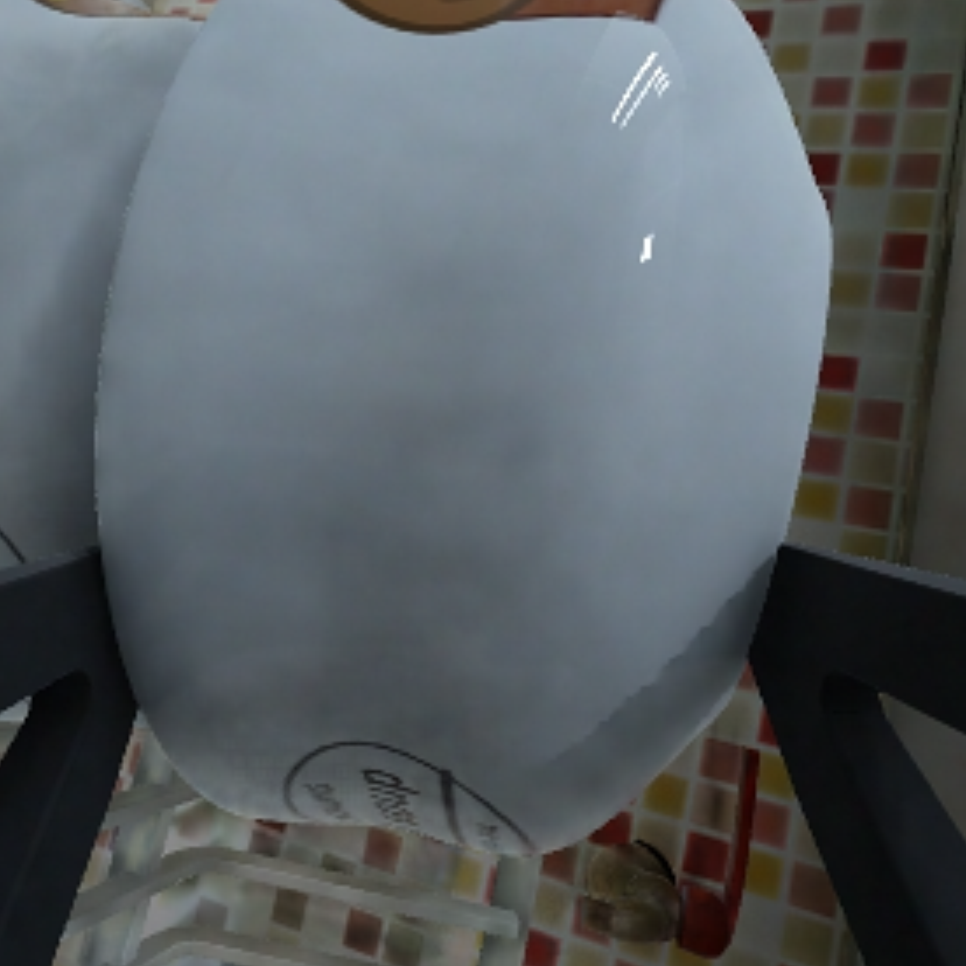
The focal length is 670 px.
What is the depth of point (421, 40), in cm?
6.2
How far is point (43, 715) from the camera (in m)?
0.063
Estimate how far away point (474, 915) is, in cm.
20.5
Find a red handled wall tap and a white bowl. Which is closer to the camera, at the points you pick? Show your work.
Red handled wall tap: pixel (638, 908), depth ≈ 29.9 cm
White bowl: pixel (421, 327), depth ≈ 5.5 cm
Depths: 5.5 < 29.9
Answer: white bowl
